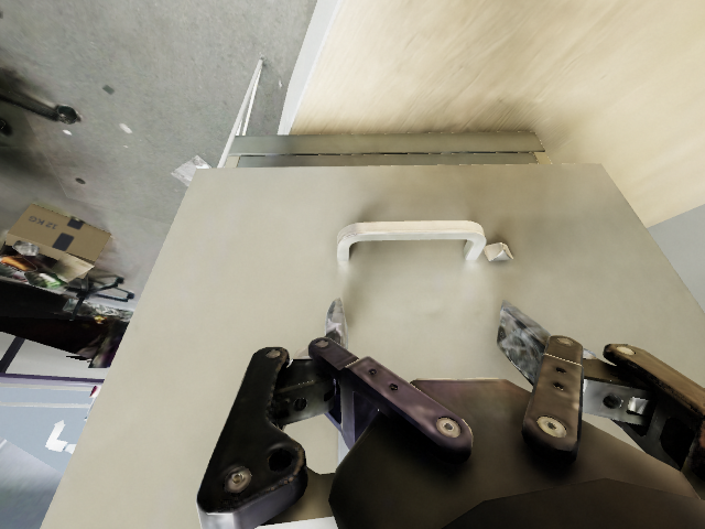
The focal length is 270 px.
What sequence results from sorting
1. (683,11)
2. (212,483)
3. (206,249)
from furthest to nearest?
(683,11) → (206,249) → (212,483)

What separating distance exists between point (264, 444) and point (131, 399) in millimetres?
124

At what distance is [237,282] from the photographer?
179 millimetres

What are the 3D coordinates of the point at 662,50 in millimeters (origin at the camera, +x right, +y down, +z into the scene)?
(306, -212, 270)

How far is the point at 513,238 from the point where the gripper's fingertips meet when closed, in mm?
93

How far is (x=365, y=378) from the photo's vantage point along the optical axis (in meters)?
0.09

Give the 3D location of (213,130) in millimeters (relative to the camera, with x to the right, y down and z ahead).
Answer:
(-665, -639, 1303)

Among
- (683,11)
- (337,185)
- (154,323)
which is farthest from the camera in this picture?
(683,11)

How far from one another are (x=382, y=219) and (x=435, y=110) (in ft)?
0.67

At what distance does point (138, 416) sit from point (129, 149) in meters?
1.75

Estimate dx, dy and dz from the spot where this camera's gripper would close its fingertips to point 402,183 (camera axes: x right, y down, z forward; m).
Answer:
(0.004, -0.095, 0.054)

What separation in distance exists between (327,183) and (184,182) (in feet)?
5.57

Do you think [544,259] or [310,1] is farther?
[310,1]

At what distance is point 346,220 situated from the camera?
0.671 ft

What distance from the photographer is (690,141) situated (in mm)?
355

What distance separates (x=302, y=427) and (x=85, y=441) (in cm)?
10.7

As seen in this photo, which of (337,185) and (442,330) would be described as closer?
(442,330)

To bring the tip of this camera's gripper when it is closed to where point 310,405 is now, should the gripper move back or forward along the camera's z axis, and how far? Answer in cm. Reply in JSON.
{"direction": "back", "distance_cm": 7.0}

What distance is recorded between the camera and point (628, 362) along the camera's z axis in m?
0.10

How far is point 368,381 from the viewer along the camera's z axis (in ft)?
0.28

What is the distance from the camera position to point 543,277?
0.18 meters

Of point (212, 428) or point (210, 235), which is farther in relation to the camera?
point (210, 235)

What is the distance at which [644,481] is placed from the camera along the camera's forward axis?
0.202 ft

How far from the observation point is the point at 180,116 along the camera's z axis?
4.080ft

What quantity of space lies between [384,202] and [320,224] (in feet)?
0.18

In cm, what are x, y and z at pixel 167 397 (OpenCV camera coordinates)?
(-9.8, 7.0, 14.5)

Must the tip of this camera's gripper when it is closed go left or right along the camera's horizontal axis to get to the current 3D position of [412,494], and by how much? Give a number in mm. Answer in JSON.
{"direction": "left", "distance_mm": 25}
